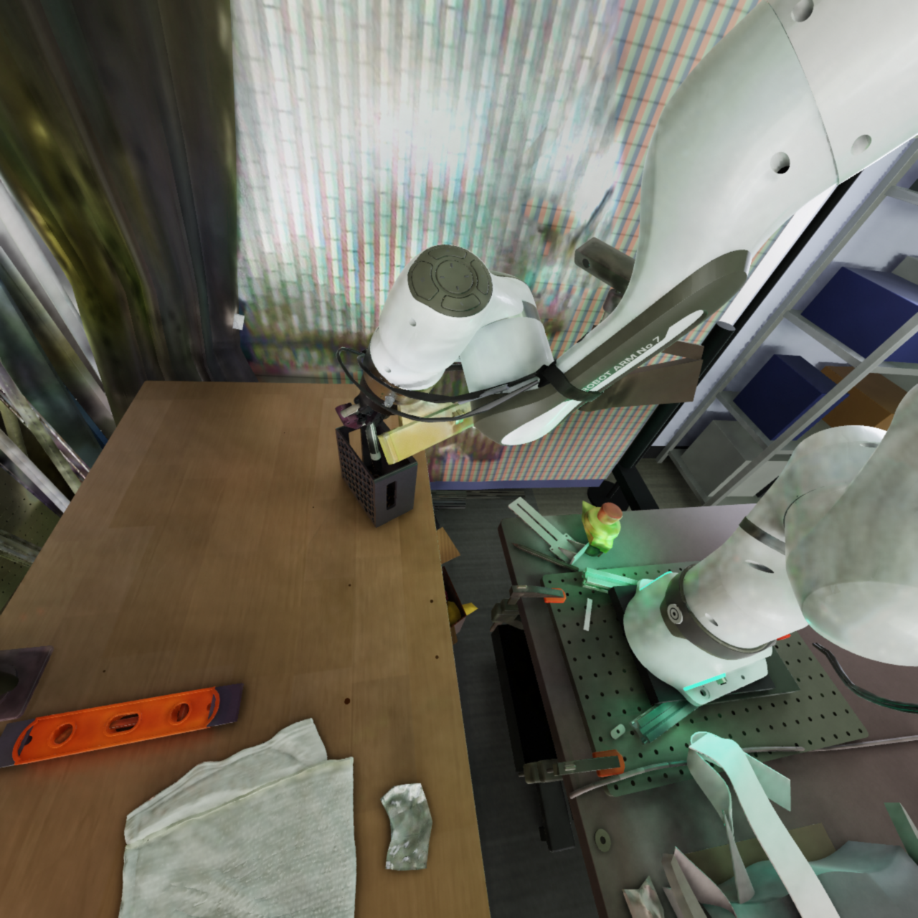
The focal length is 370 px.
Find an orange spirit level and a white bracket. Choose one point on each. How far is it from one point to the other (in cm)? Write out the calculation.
Orange spirit level: at (152, 722), depth ≈ 43.5 cm
White bracket: at (561, 549), depth ≈ 72.6 cm
Difference across the image ≈ 57.5 cm
Depth difference = 72.6 − 43.5 = 29.1 cm
Total distance = √(difference across the image² + depth difference²) = √(57.5² + 29.1²) = 64.4 cm
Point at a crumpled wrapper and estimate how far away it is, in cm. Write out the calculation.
Pixel: (407, 803)
Edge pixels: (391, 828), (431, 825)
Size in pixels = √((431 − 391)² + (828 − 825)²) = 40 px
Real size ≈ 4.5 cm
Distance = focal length × real size / size in pixels = 370 × 4.5 / 40 = 41.6 cm
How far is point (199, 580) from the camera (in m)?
0.562
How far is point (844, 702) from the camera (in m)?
0.604
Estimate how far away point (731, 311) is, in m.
1.428
